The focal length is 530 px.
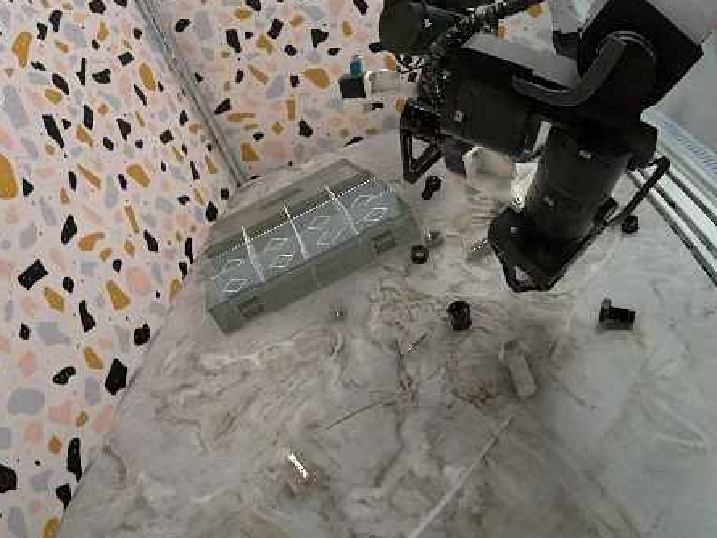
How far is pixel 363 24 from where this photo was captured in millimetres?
1061

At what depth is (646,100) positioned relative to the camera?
253mm

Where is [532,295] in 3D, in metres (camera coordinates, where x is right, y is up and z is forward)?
(0.180, -0.028, 0.526)

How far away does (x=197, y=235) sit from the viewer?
1.02 metres

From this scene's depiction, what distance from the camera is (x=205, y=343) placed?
26.80 inches

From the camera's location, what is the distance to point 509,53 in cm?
30.1

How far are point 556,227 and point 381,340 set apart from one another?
253mm

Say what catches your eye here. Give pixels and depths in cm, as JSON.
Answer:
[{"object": "silver screw", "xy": [521, 376], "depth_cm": 42.7}, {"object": "grey compartment container", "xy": [244, 255], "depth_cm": 76.3}]

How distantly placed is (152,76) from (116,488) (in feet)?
2.75

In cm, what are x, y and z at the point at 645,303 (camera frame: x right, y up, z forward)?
(27.2, -3.4, 45.2)

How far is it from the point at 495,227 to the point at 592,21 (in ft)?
0.58

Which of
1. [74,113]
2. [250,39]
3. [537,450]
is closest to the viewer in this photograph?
[537,450]

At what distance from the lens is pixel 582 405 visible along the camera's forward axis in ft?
1.30

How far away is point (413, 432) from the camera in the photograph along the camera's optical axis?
0.44 meters

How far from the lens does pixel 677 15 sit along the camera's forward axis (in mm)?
217

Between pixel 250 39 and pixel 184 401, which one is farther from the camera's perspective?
pixel 250 39

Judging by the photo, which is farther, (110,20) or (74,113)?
(110,20)

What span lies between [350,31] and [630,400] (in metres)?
0.96
